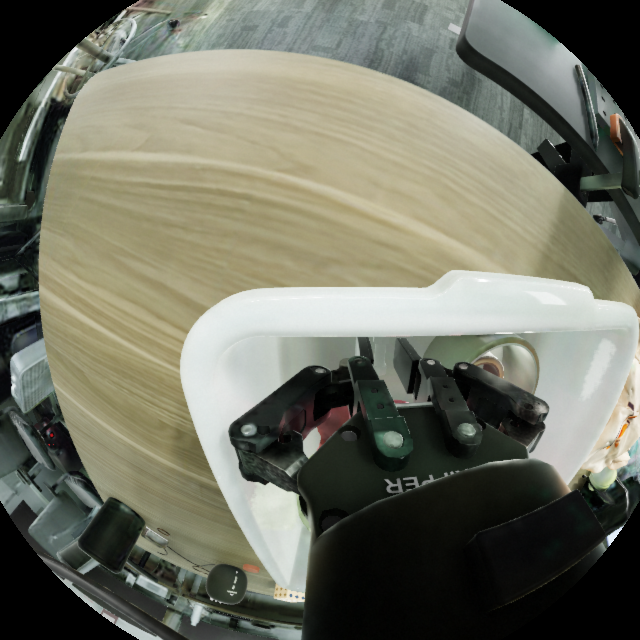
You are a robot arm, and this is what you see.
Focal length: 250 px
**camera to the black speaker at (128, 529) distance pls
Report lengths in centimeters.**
28.2 centimeters.

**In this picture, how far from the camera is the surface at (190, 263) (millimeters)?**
168 millimeters.

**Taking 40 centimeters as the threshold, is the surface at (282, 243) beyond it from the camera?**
No.

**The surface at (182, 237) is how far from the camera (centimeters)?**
16.2 centimeters.

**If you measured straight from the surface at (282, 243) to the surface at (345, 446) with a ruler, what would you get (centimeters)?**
13.0 centimeters.

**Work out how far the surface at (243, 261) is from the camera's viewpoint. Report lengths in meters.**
0.166 meters.

